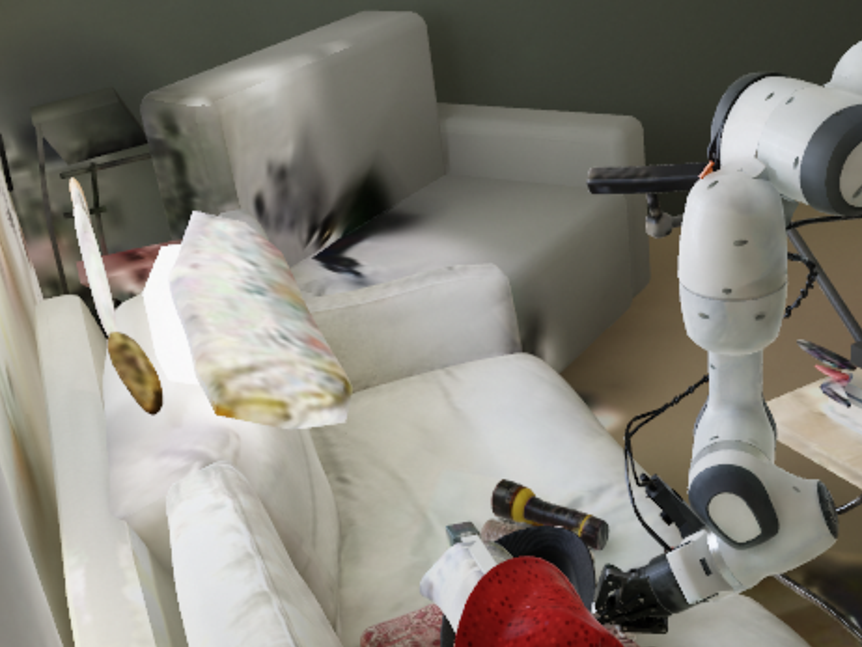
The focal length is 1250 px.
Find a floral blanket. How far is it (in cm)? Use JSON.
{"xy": [206, 329], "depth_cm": 186.8}
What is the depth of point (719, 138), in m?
1.264
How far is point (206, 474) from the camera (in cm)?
166.1
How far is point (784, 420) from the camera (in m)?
1.720
